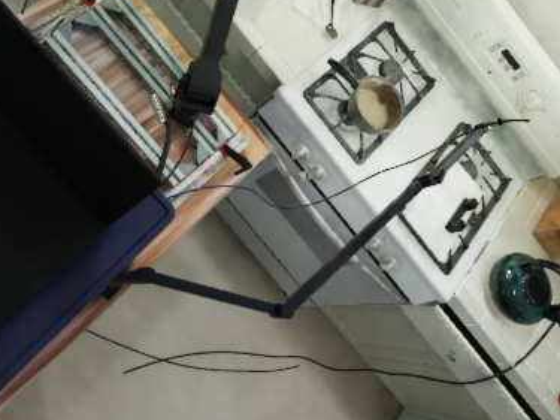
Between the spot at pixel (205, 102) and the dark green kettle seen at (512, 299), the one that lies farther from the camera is the dark green kettle seen at (512, 299).
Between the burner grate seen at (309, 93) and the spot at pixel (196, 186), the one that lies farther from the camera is the burner grate seen at (309, 93).
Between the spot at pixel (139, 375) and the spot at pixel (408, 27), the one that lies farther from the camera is the spot at pixel (139, 375).
